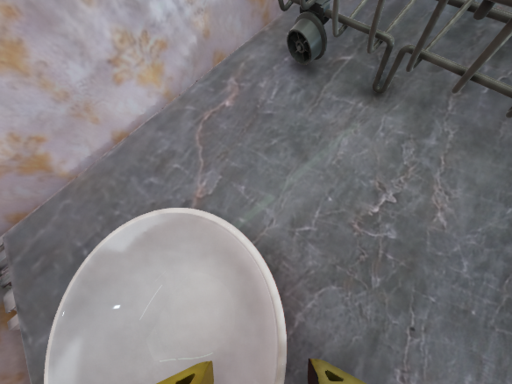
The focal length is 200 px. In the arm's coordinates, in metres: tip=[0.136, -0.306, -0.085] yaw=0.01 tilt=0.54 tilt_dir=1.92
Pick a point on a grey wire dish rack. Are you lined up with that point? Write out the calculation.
Grey wire dish rack: at (305, 51)
Spot straight below the gripper: (265, 358)
Gap right in the image ≈ 0.032 m
Gap up in the image ≈ 0.219 m
Image right, in the arm's axes = (cos(yaw), sin(yaw)) = (cos(0.01), sin(0.01)) = (1.000, 0.010)
Image up, in the arm's axes = (-sin(yaw), cos(yaw)) = (-0.010, 1.000)
Move = gap right × image right + gap up × image up = 0.032 × (1.000, 0.010) + 0.219 × (-0.010, 1.000) = (0.030, 0.219) m
Target = tip + move = (0.136, -0.306) + (0.030, 0.219) = (0.166, -0.087) m
Length of the move = √(0.030² + 0.219²) = 0.221 m
Lined up (within 0.02 m)? 0.221 ≥ 0.02, so no
